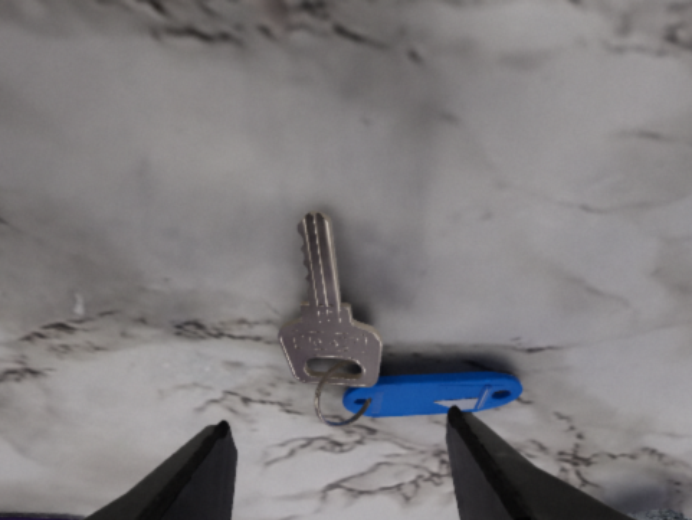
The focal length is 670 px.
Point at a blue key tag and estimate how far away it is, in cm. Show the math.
Pixel: (479, 389)
Opposite edges: (342, 398), (522, 389)
Size in the image = sqrt((522 - 342)^2 + (398 - 389)^2) = 180 px
Physical size ≈ 4.9 cm
Depth = focal length * physical size / size in the image = 670 * 4.9 / 180 = 18.2 cm
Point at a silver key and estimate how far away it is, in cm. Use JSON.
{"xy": [322, 307], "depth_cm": 15.8}
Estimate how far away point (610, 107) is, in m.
0.136
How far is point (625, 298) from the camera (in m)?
0.173
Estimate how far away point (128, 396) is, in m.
0.178
